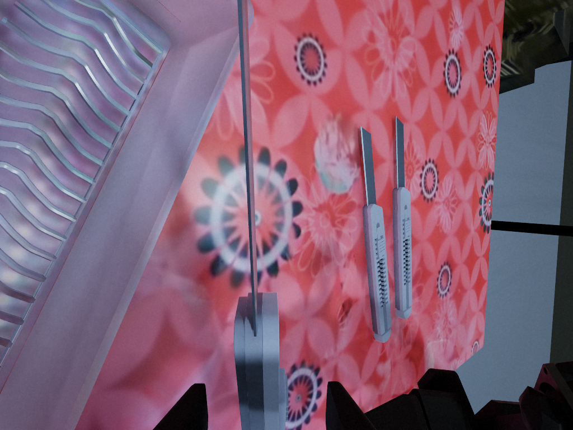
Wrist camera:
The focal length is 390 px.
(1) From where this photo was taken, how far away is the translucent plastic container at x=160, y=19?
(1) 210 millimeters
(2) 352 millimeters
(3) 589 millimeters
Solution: 1
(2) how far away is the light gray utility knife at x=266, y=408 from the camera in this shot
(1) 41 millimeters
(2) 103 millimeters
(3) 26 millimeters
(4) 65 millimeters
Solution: 2
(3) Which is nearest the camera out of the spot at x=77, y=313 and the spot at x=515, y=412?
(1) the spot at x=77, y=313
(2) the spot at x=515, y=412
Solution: 1
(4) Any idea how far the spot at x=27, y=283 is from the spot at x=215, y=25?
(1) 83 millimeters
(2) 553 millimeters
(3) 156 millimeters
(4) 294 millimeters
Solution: 3
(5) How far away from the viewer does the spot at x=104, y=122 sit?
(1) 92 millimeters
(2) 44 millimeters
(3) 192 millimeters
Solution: 3
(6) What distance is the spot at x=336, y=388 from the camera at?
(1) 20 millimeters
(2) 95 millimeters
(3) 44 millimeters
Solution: 2
